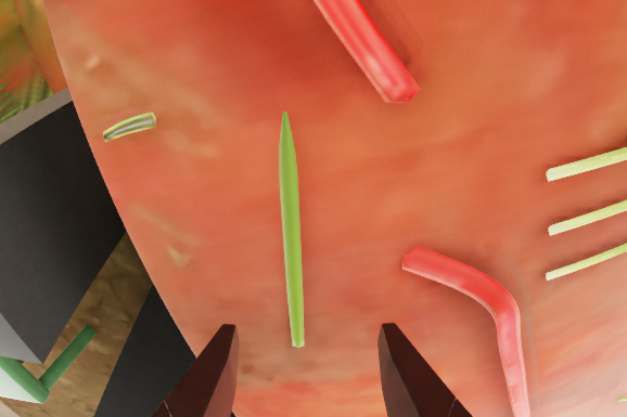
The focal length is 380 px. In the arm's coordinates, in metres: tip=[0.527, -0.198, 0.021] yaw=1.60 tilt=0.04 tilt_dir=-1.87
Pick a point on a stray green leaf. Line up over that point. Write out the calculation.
Stray green leaf: pixel (291, 272)
Spot straight below the gripper: (310, 263)
Error right in the picture ≈ -0.007 m
Error up in the picture ≈ -0.003 m
Picture right, in the arm's axes = (cos(yaw), sin(yaw)) = (cos(1.60), sin(1.60)) = (-0.029, 1.000)
Picture up, in the arm's axes = (-sin(yaw), cos(yaw)) = (-1.000, -0.029)
Move = error right · picture right + error up · picture up = -0.007 · (-0.029, 1.000) + (-0.003) · (-1.000, -0.029) = (0.003, -0.007) m
New position = tip + move = (0.527, -0.198) + (0.003, -0.007) = (0.530, -0.205) m
Length of the move = √(0.003² + (-0.007)²) = 0.008 m
Already lined up (within 0.02 m)? 0.008 < 0.02, so yes
